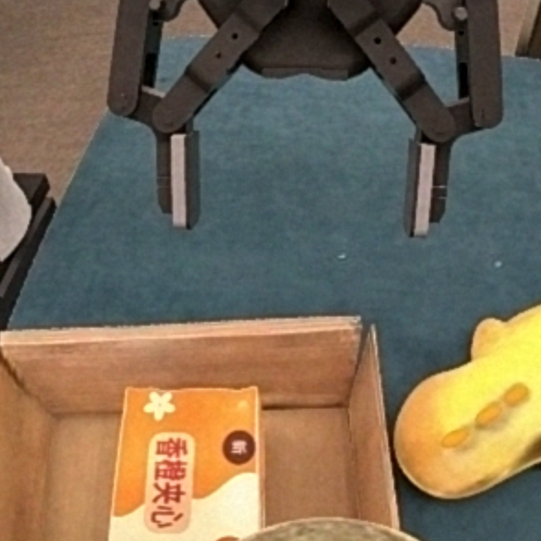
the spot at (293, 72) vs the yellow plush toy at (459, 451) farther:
The yellow plush toy at (459, 451)
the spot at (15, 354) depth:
0.40 metres
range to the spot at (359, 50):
0.21 metres
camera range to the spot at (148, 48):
0.22 metres
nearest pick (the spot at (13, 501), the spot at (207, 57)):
The spot at (207, 57)
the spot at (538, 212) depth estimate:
0.60 metres
